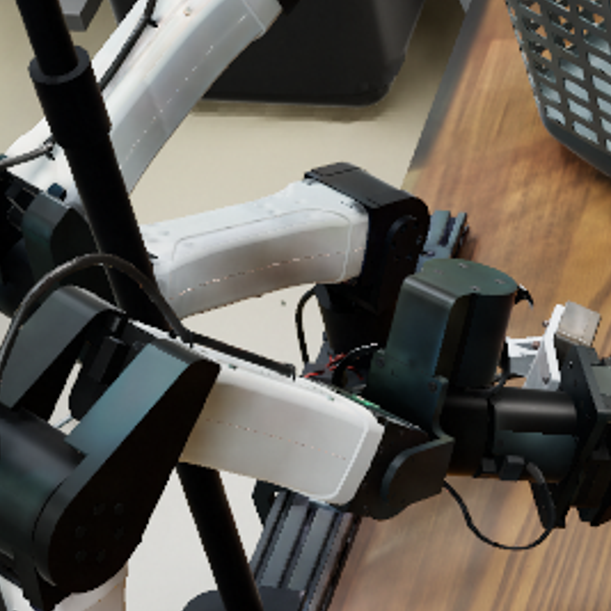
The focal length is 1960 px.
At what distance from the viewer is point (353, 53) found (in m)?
2.735

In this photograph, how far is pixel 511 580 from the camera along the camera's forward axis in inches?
51.44

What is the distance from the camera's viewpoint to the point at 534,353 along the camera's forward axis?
1247mm

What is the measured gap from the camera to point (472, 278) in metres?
1.133

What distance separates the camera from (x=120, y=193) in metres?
1.026

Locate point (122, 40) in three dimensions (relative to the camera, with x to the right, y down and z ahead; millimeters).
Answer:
(-106, -153, 1158)

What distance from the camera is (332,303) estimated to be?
1.395m

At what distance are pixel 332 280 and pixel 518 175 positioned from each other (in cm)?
30.5

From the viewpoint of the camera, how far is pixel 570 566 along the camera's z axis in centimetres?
130.4

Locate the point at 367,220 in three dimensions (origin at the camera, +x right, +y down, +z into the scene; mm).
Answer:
(42, -57, 1330)

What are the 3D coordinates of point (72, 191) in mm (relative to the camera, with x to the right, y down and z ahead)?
(-132, -64, 1124)

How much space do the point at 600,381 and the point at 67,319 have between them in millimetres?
372

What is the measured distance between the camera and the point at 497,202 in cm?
156.6

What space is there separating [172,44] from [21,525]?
36.9 centimetres

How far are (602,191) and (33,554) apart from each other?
2.592ft

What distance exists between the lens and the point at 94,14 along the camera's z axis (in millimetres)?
3131
